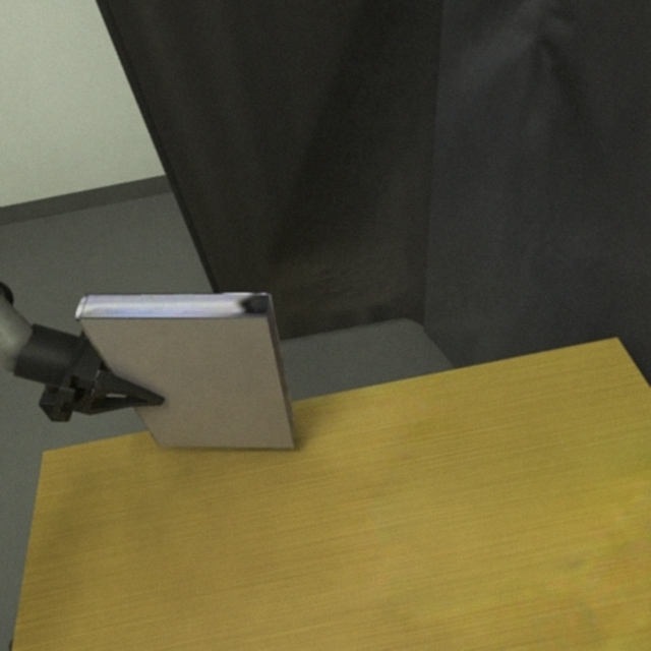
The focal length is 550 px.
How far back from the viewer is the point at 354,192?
1289mm

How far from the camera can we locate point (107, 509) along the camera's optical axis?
0.674 meters

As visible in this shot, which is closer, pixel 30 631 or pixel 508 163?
pixel 30 631

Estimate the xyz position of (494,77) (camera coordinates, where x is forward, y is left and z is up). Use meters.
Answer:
(0.893, -0.277, 0.405)

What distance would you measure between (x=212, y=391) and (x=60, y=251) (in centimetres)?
182.1

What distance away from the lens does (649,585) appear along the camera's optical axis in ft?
1.846

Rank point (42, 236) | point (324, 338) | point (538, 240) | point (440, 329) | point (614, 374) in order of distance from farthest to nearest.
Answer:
1. point (42, 236)
2. point (324, 338)
3. point (440, 329)
4. point (538, 240)
5. point (614, 374)

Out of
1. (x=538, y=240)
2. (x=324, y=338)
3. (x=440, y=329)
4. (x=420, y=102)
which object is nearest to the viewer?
(x=538, y=240)

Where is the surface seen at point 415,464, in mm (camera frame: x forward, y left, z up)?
(668, -110, -170)

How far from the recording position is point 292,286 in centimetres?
150.5

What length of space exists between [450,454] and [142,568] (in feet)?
1.262

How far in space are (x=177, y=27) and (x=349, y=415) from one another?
0.739 metres

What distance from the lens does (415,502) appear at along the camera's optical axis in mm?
639

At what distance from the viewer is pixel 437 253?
4.407ft

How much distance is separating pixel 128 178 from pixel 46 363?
1857 mm

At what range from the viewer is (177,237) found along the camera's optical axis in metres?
2.095

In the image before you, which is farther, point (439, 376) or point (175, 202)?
point (175, 202)

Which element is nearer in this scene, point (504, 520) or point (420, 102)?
point (504, 520)

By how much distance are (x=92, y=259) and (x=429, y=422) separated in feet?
5.724

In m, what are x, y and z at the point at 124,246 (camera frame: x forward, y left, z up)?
(2.094, 0.771, 0.302)

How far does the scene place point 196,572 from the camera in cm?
61.7

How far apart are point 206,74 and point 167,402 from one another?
2.297 ft

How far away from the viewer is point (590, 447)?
659 mm
